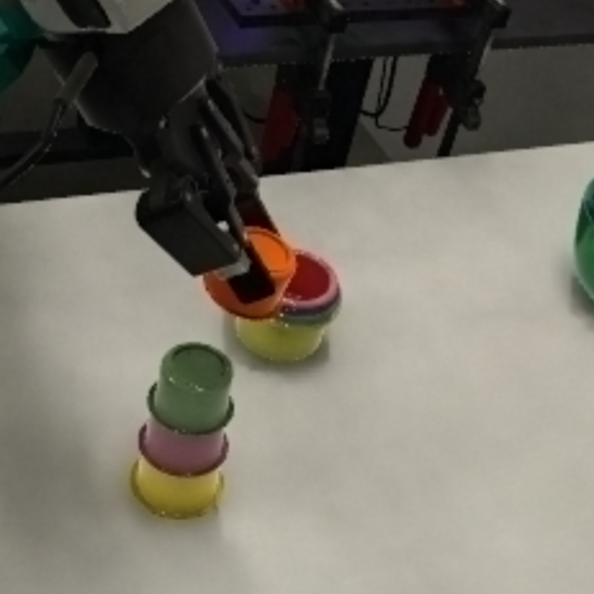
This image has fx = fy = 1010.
the green stacking cup @ x=201, y=397 further from lens than the point at x=153, y=320
Reply YES or NO.

NO.

Find the distance between the point at x=153, y=320 and the green stacking cup @ x=201, y=397. Reply in plain English.

About 215 mm, straight-line.

is the point at x=435, y=497 nearer to camera compared to the point at x=574, y=124
Reply YES or NO.

YES.

Roughly how far is the point at x=356, y=70 from the point at x=435, y=497 in the actual scene? Reply in plain English.

About 534 mm apart.

Which is the far one, the point at x=456, y=358 or the point at x=356, y=70? Reply in plain English.

The point at x=356, y=70 lies farther out.

Could you check if the point at x=55, y=356 is closer to the camera than 1000 mm? Reply YES or NO.

YES.

Quick one: depth of the point at x=168, y=528? Reply in plain English.

654 mm from the camera.

What is the Euclidean distance between the point at x=574, y=124 and the point at x=456, y=358? Reply in plain English.

About 986 mm, straight-line.

